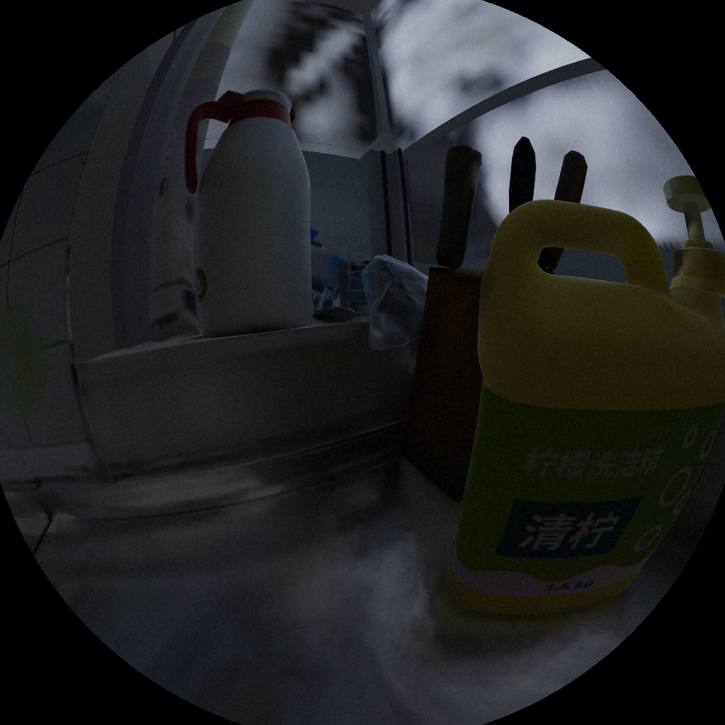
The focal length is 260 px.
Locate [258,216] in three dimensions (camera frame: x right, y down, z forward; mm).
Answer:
(-95, -133, 202)

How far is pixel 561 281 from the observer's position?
72 millimetres

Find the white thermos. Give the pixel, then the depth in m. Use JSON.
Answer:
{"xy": [247, 180], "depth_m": 0.188}

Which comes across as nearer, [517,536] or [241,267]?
[517,536]

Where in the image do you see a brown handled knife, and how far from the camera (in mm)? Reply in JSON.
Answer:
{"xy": [573, 162], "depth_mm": 89}

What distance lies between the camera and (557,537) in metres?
0.073

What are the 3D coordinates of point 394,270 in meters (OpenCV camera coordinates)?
(0.034, -0.098, 0.269)

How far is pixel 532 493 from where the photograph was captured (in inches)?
3.05

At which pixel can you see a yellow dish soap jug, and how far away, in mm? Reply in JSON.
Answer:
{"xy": [591, 459], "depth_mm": 64}

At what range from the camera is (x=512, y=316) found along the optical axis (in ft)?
0.258

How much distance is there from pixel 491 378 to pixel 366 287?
0.204 meters

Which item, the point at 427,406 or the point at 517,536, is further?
the point at 427,406

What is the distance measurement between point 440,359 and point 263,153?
0.863ft

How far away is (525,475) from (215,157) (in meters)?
0.347

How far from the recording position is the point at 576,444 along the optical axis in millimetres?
67

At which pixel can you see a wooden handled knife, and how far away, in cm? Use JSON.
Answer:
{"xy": [455, 219], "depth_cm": 17.7}

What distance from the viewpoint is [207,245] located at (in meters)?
0.203

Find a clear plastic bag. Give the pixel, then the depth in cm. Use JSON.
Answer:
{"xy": [406, 299], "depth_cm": 23.8}

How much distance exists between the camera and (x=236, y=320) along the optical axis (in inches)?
8.54

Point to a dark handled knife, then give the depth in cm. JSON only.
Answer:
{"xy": [520, 197], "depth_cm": 12.9}

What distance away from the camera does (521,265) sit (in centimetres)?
8.1

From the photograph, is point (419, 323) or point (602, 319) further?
point (419, 323)

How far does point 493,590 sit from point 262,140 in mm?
400
